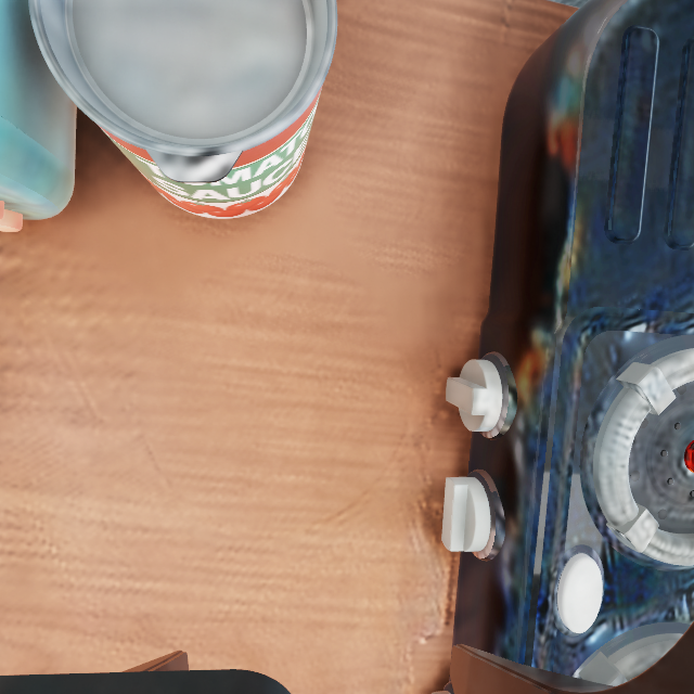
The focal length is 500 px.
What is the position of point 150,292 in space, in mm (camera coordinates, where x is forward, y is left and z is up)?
(190, 75, 21)

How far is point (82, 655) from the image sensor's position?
0.644 ft

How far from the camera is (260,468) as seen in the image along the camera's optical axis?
0.665 feet

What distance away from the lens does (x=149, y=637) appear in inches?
7.87

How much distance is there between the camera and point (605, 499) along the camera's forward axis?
0.177 meters

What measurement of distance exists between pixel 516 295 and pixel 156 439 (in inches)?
5.90

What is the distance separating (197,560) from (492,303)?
0.160m

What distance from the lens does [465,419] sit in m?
0.201

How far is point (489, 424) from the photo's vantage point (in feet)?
0.617

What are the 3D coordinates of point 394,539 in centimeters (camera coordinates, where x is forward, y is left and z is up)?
(21.4, -2.0, -8.3)

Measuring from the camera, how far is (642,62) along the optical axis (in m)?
0.169

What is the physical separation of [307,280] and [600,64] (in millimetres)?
127

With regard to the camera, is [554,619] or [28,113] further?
[554,619]

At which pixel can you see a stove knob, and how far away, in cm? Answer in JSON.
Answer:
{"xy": [474, 390], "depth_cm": 18.3}

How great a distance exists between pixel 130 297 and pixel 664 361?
197mm

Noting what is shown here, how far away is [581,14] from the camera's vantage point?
0.570ft

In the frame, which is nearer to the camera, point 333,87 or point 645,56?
point 645,56

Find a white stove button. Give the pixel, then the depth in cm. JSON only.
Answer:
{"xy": [576, 591], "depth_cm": 18.0}
